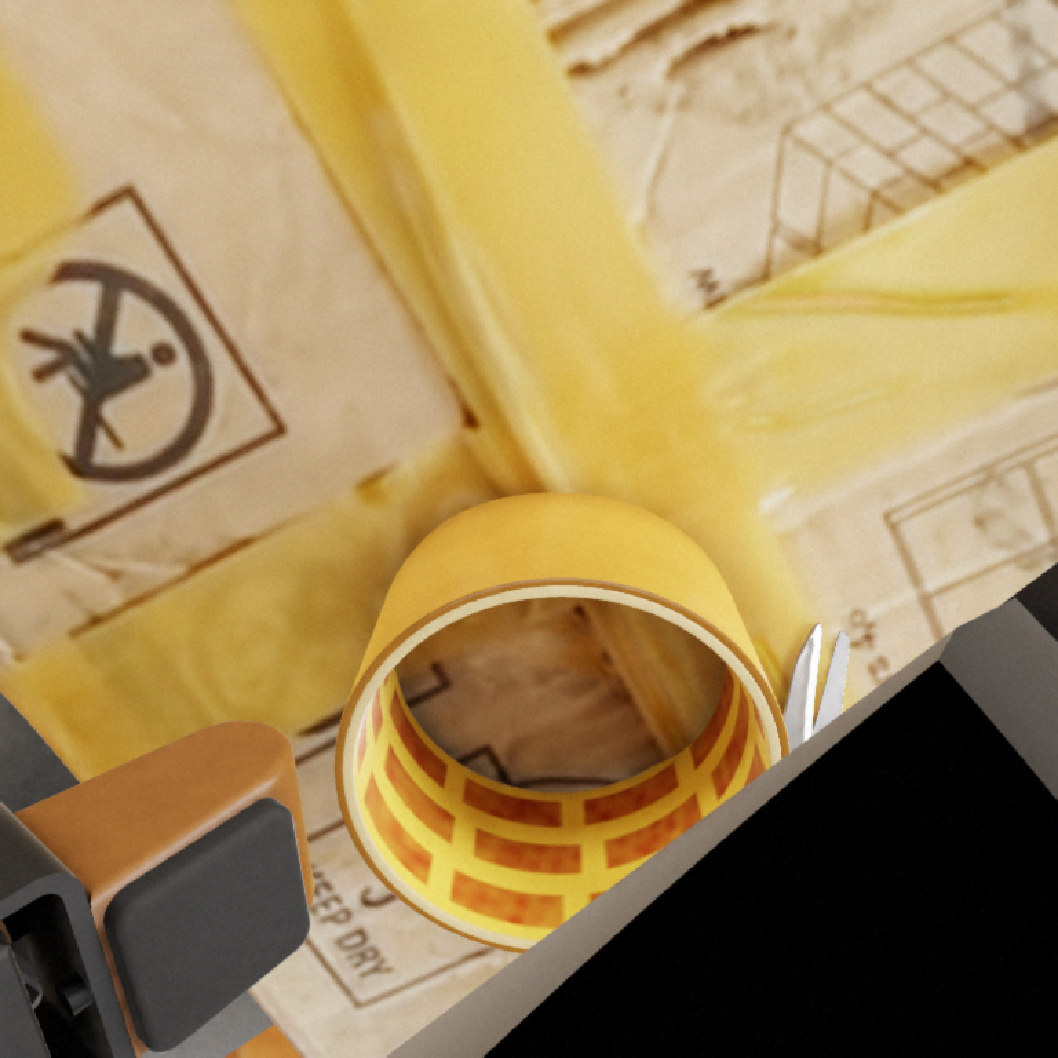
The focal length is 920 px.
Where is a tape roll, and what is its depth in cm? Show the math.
Position in the image: (419, 842)
Edge pixels: (350, 837), (714, 564)
Size in the image = sqrt((714 - 350)^2 + (837 - 564)^2) = 455 px
True size ≈ 8.6 cm
Distance from the camera = focal length * true size / size in the image = 920 * 8.6 / 455 = 17.4 cm
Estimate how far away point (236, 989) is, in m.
0.104
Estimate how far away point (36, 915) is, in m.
0.097
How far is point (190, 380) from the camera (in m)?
0.186
